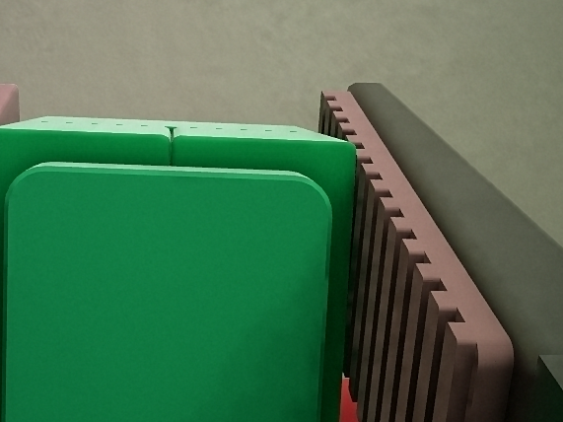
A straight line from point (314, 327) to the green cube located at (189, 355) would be 1.0 cm long.
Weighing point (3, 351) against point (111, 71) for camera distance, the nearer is point (3, 351).
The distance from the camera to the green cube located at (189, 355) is 8.1 cm.
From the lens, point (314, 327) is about 8.2 cm away.
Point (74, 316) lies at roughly 7.9 cm from the camera.
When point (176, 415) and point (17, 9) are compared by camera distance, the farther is point (17, 9).
